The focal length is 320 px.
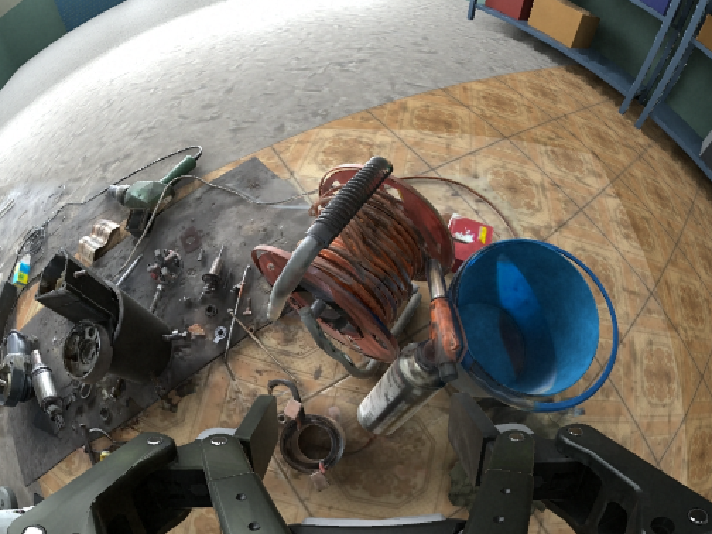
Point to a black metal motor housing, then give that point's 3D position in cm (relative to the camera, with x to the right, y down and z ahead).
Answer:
[92,298], at (-36.0, 4.3, 33.4)

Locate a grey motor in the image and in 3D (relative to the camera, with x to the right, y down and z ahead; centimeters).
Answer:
(14,382), at (-71.7, 24.1, 36.6)

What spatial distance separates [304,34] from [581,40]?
54.16 inches

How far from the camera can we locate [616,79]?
3.146 ft

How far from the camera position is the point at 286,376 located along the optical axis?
50.3 centimetres

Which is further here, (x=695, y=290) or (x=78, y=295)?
(x=695, y=290)

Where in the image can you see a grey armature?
[40, 369]

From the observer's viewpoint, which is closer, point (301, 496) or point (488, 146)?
point (301, 496)

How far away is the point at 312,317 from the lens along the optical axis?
1.271 ft

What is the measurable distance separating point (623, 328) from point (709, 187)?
4.053ft

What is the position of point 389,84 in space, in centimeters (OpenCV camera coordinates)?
(11.0, -60.2, 93.7)

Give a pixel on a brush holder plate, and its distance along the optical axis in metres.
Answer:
(161, 277), 0.550 metres

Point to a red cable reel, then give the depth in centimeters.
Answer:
[351, 230], 37.2 centimeters

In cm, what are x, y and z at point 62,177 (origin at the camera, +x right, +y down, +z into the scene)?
(-106.1, -32.7, 78.8)

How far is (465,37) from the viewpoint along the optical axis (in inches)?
47.91

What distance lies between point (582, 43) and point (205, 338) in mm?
1990

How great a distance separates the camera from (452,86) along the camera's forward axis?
3.096 feet

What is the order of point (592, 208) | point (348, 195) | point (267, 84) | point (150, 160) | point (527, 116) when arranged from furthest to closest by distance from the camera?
point (267, 84), point (527, 116), point (150, 160), point (592, 208), point (348, 195)

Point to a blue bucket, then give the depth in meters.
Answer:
(534,300), 0.480 meters

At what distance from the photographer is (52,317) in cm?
52.2

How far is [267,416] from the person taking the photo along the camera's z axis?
104mm

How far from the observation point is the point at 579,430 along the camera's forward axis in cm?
6.9

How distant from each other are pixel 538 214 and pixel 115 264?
1004 mm
